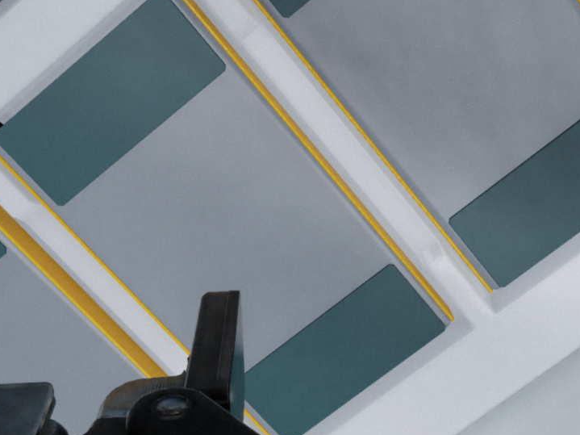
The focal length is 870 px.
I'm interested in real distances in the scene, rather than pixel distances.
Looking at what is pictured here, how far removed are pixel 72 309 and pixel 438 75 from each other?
0.116 m

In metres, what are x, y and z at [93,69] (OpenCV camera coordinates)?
(-0.049, -0.037, 0.216)

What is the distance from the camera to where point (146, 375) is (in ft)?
0.803

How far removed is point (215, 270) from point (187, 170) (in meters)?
0.029

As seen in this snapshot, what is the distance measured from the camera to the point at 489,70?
221 millimetres

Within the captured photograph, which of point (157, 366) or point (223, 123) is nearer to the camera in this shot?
point (223, 123)

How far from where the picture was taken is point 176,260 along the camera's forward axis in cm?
23.4

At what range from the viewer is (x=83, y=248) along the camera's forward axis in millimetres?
240

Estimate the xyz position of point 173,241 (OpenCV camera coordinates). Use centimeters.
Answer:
(-3.1, 0.6, 23.2)

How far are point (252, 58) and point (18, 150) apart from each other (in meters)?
0.064

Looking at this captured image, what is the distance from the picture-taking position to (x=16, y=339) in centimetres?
24.0

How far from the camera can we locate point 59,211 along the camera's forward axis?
0.228 m

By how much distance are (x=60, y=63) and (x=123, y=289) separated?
0.211 ft

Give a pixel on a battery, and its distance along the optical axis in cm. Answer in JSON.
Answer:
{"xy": [160, 113], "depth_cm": 22.1}

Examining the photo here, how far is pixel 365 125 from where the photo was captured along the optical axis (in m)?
0.224

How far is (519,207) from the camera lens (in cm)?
23.2

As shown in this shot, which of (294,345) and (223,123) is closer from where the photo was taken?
(223,123)
